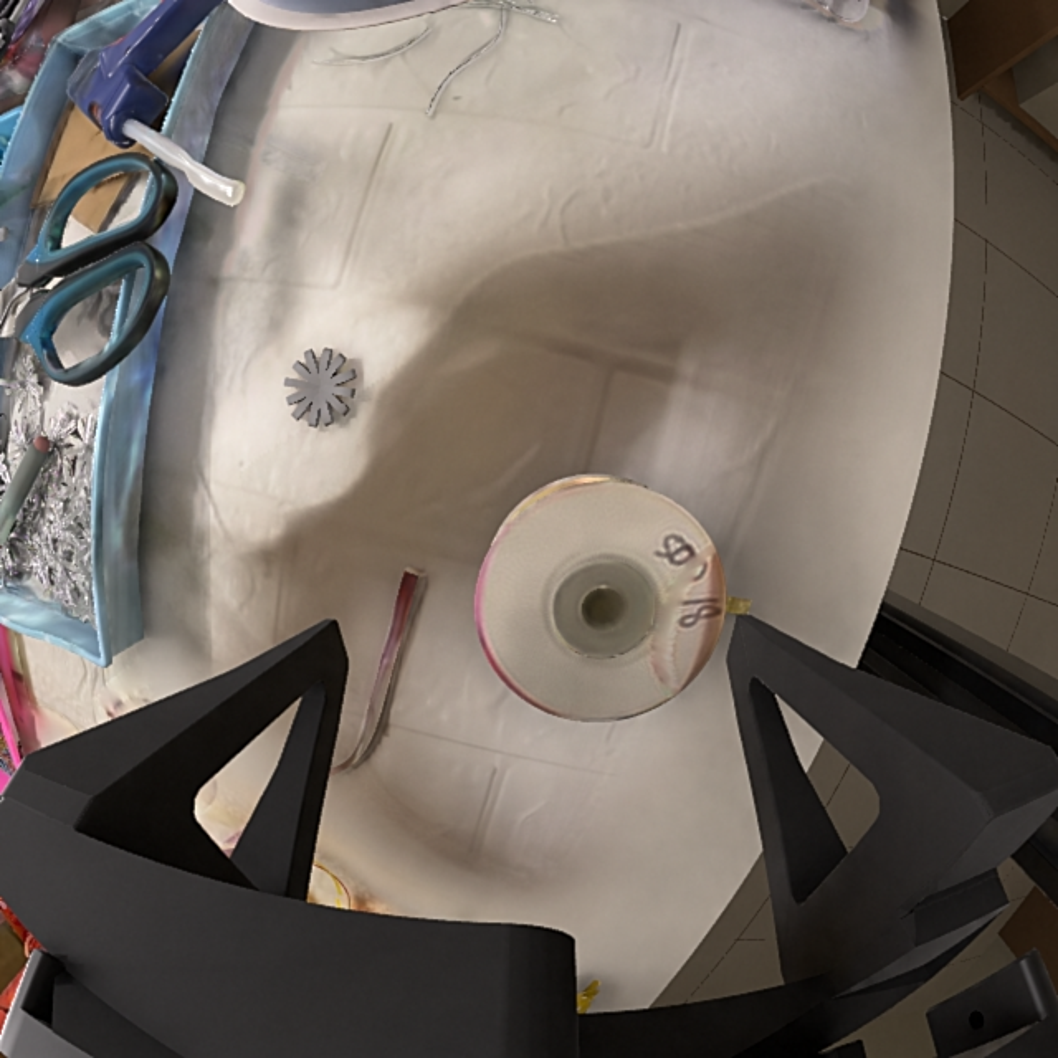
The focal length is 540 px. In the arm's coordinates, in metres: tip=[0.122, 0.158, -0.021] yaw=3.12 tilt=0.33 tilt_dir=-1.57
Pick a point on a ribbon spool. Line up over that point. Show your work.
Ribbon spool: at (574, 577)
Where the gripper would land: (538, 607)
Error right in the image ≈ 0.009 m
Error up in the image ≈ 0.007 m
Image right, in the arm's axes = (cos(yaw), sin(yaw)) = (cos(3.12), sin(3.12)) = (-1.000, 0.022)
Image up, in the arm's axes = (-sin(yaw), cos(yaw)) = (-0.022, -1.000)
Move = error right × image right + error up × image up = 0.009 × (-1.000, 0.022) + 0.007 × (-0.022, -1.000) = (-0.009, -0.007) m
Goal = tip + move = (0.122, 0.158) + (-0.009, -0.007) = (0.113, 0.151) m
Distance to move = √((-0.009)² + (-0.007)²) = 0.011 m
Lined up already (within 0.02 m)? 0.011 < 0.02, so yes
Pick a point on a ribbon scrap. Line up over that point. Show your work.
Ribbon scrap: at (382, 675)
Where the gripper would land: (538, 607)
Error right in the image ≈ -0.063 m
Error up in the image ≈ -0.047 m
Image right, in the arm's axes = (cos(yaw), sin(yaw)) = (cos(3.12), sin(3.12)) = (-1.000, 0.022)
Image up, in the arm's axes = (-sin(yaw), cos(yaw)) = (-0.022, -1.000)
Move = error right × image right + error up × image up = -0.063 × (-1.000, 0.022) + (-0.047) × (-0.022, -1.000) = (0.064, 0.046) m
Goal = tip + move = (0.122, 0.158) + (0.064, 0.046) = (0.186, 0.204) m
Distance to move = √(0.064² + 0.046²) = 0.079 m
Lined up already (within 0.02 m)? 0.079 ≥ 0.02, so no
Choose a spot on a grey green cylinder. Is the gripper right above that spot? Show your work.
Grey green cylinder: at (14, 498)
Where the gripper would land: (538, 607)
Error right in the image ≈ -0.245 m
Error up in the image ≈ 0.033 m
Image right, in the arm's axes = (cos(yaw), sin(yaw)) = (cos(3.12), sin(3.12)) = (-1.000, 0.022)
Image up, in the arm's axes = (-sin(yaw), cos(yaw)) = (-0.022, -1.000)
Move = error right × image right + error up × image up = -0.245 × (-1.000, 0.022) + 0.033 × (-0.022, -1.000) = (0.244, -0.038) m
Goal = tip + move = (0.122, 0.158) + (0.244, -0.038) = (0.366, 0.120) m
Distance to move = √(0.244² + (-0.038)²) = 0.247 m
Lined up (within 0.02 m)? 0.247 ≥ 0.02, so no
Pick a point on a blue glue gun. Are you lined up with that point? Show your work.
Blue glue gun: at (118, 86)
Where the gripper would land: (538, 607)
Error right in the image ≈ -0.173 m
Error up in the image ≈ 0.208 m
Image right, in the arm's axes = (cos(yaw), sin(yaw)) = (cos(3.12), sin(3.12)) = (-1.000, 0.022)
Image up, in the arm's axes = (-sin(yaw), cos(yaw)) = (-0.022, -1.000)
Move = error right × image right + error up × image up = -0.173 × (-1.000, 0.022) + 0.208 × (-0.022, -1.000) = (0.168, -0.212) m
Goal = tip + move = (0.122, 0.158) + (0.168, -0.212) = (0.290, -0.054) m
Distance to move = √(0.168² + (-0.212)²) = 0.270 m
Lined up (within 0.02 m)? 0.270 ≥ 0.02, so no
